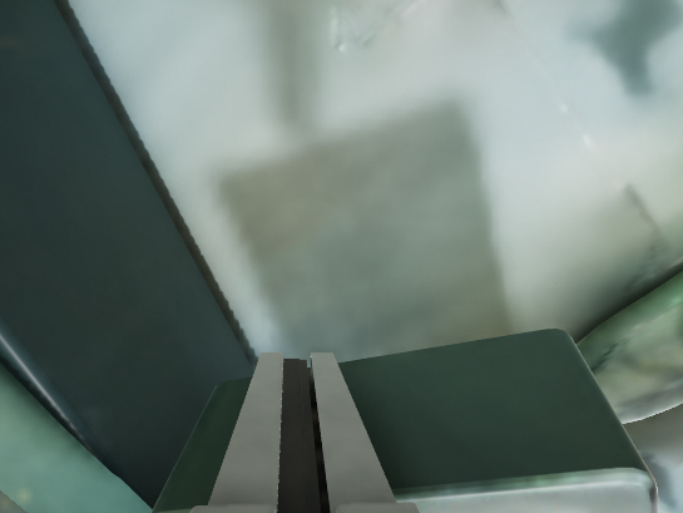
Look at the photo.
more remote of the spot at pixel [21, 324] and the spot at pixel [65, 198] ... spot at pixel [65, 198]
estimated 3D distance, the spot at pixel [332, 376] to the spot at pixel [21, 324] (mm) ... 74
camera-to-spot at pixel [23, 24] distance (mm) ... 125
